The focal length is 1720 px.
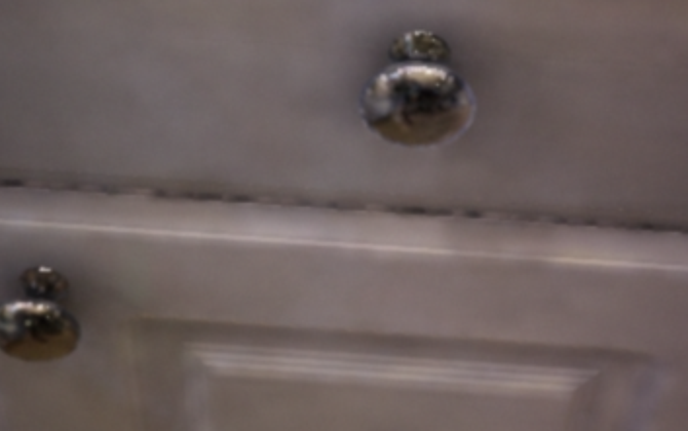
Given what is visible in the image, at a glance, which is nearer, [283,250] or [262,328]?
[283,250]

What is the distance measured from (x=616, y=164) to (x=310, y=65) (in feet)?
0.315

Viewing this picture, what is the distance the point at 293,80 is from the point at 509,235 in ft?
0.318

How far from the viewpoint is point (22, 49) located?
47.6cm

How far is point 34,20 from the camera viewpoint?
18.34 inches

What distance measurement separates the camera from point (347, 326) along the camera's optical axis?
576 mm

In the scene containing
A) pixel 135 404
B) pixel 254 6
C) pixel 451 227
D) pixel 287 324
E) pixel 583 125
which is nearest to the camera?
pixel 254 6

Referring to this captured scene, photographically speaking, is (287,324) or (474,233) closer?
(474,233)

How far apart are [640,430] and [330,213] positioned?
6.32 inches

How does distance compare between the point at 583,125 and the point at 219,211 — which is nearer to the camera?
the point at 583,125

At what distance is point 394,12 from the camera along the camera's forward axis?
45.4cm

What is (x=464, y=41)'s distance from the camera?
1.514 ft

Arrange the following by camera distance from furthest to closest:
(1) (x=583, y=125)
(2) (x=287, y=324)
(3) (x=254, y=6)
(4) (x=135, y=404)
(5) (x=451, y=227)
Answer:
(4) (x=135, y=404), (2) (x=287, y=324), (5) (x=451, y=227), (1) (x=583, y=125), (3) (x=254, y=6)

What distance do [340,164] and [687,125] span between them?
0.332ft

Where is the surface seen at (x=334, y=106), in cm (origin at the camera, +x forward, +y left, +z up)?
(48.6, 0.3, 3.1)

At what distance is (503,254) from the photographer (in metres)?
0.539

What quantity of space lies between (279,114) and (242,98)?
0.012m

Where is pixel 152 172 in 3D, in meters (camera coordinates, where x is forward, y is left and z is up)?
(0.516, 0.057, 0.013)

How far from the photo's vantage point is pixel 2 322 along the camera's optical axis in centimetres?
54.5

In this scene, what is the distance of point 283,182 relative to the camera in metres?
0.516

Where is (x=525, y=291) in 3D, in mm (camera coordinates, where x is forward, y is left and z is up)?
(553, -58, -24)

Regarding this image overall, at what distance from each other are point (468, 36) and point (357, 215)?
0.306 feet

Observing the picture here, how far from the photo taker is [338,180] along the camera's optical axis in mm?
513
